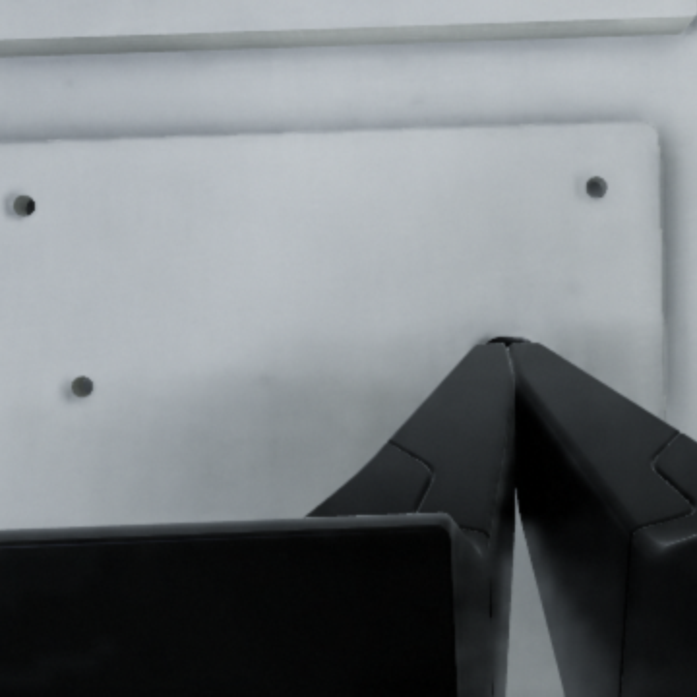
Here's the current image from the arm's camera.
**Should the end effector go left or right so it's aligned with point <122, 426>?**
Left

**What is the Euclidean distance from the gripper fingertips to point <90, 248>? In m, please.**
~0.071 m

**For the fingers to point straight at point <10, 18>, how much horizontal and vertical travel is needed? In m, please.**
Left by 0.075 m; up by 0.040 m

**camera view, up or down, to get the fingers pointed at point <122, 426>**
Down

